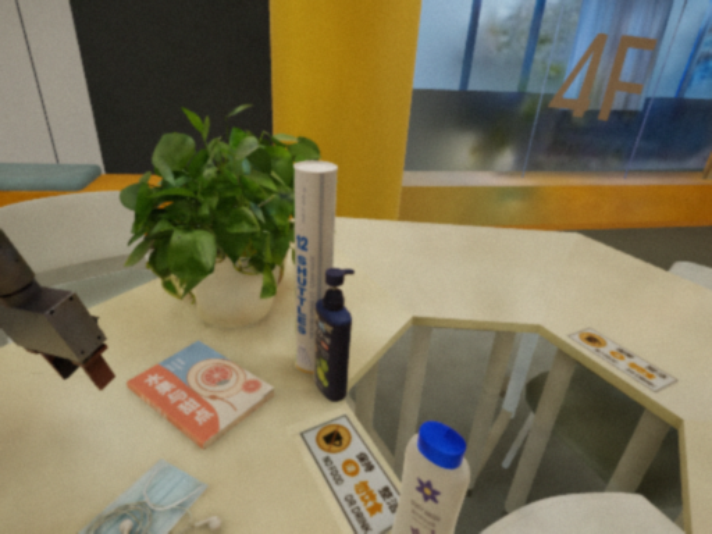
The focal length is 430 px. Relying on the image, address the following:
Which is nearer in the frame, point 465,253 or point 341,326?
point 341,326

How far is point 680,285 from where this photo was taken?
124.3 centimetres

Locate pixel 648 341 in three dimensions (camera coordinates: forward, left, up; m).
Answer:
(0.986, -0.664, -0.169)

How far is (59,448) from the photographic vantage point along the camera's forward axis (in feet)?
2.13

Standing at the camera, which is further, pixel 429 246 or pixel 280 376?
pixel 429 246

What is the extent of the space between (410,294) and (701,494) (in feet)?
2.15

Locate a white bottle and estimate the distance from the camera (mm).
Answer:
[423, 497], 471 mm

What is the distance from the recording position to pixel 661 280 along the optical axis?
1.27 metres

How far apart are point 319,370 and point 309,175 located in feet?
1.11

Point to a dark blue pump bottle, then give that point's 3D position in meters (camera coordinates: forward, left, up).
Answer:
(331,334), at (0.699, 0.039, -0.108)

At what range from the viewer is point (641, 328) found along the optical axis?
1.03 meters

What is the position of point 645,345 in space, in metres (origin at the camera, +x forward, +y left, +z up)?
(0.971, -0.648, -0.176)

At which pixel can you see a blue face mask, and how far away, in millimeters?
[167,484], 605 millimeters

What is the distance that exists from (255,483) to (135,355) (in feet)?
1.27

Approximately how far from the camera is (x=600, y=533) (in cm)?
56.3

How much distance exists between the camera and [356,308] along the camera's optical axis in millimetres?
1040

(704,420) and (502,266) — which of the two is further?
(502,266)

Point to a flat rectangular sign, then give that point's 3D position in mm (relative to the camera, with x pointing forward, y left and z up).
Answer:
[327,442], at (686, 45, -277)

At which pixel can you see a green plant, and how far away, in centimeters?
[238, 235], 78.3 centimeters

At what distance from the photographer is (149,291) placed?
1.05 metres

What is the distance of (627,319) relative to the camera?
1066 millimetres

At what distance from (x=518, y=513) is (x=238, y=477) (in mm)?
388
